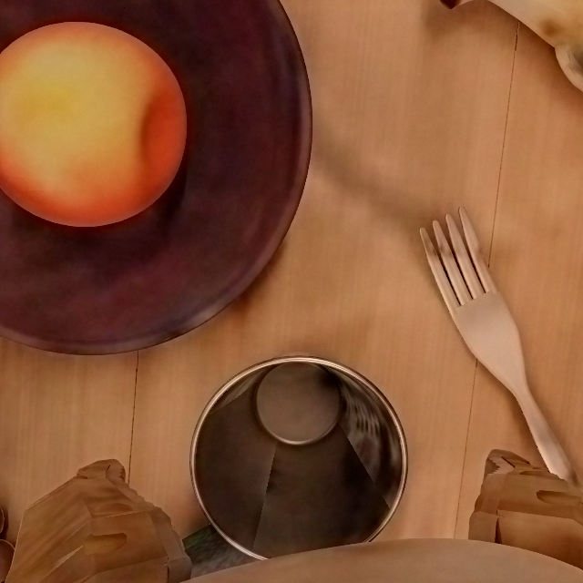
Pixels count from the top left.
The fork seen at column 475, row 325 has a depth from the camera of 27.1 cm.
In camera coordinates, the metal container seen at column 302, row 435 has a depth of 27.6 cm.
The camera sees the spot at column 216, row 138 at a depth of 26.2 cm.
